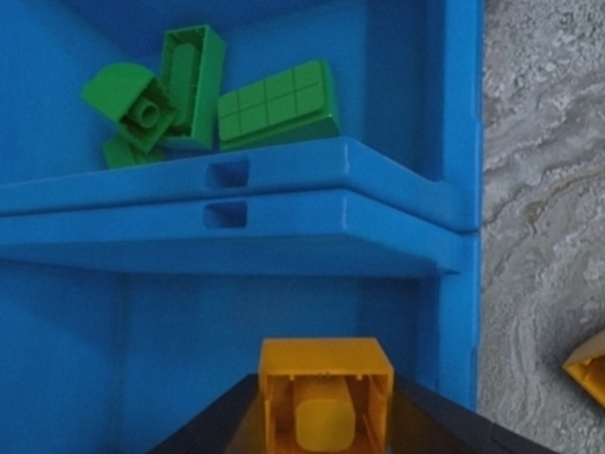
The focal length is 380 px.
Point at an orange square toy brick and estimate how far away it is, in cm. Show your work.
Location: (329, 387)
Endpoints: (260, 410), (390, 410)
Apparent span = 390 - 260 = 130 px
Physical span ≈ 3.1 cm
Depth = focal length · physical span / apparent span = 380 · 3.1 / 130 = 9.1 cm
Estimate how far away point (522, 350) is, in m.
0.167
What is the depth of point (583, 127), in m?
0.162
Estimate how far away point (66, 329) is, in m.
0.225
